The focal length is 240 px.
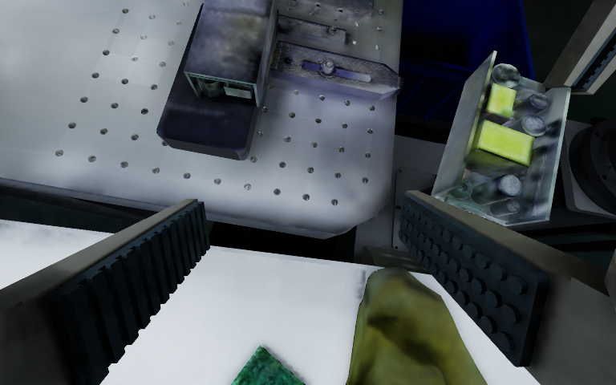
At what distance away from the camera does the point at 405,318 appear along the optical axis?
209 millimetres

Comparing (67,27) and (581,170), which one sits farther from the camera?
(581,170)

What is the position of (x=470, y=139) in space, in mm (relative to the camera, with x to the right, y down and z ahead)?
(95, -31, 140)

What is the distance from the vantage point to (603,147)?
0.309 m

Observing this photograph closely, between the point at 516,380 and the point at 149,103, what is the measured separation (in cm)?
40.7

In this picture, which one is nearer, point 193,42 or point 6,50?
point 193,42

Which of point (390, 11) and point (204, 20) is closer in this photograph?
point (204, 20)

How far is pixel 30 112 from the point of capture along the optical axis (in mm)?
198

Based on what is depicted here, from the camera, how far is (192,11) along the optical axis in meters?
0.241

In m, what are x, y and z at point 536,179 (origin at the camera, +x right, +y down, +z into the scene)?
(0.136, -0.008, 0.142)

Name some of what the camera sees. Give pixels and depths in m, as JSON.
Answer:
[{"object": "metal clamp bar", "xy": [322, 76], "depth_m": 0.228}]

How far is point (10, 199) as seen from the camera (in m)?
0.874

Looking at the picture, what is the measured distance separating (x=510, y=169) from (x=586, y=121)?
1.820 metres

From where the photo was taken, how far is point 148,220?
2.67 inches

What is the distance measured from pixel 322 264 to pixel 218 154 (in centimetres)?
13.2

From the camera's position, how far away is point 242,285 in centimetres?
20.3

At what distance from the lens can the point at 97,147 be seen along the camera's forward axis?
0.197m

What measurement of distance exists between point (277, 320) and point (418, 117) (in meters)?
1.042
